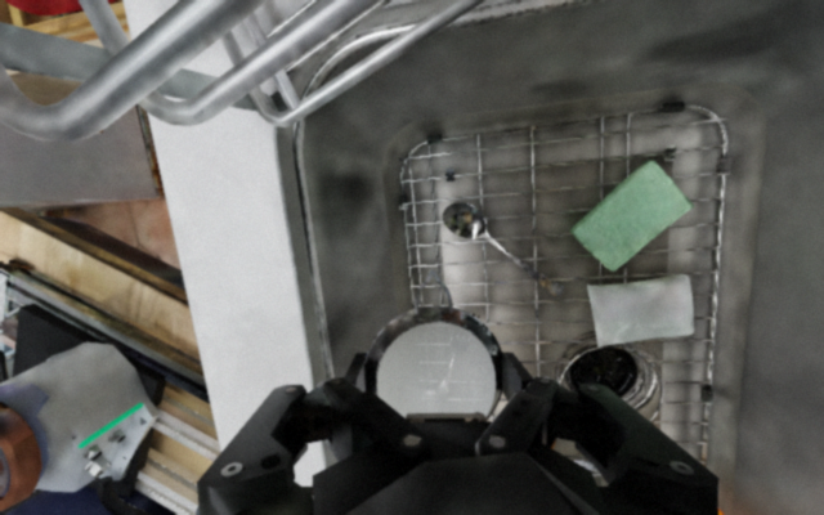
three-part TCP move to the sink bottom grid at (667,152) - Right 26.0 cm, up 16.2 cm, forward 16.8 cm
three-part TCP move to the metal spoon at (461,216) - Right 4.7 cm, up 9.6 cm, forward 20.9 cm
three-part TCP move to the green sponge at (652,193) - Right 24.5 cm, up 11.9 cm, forward 16.6 cm
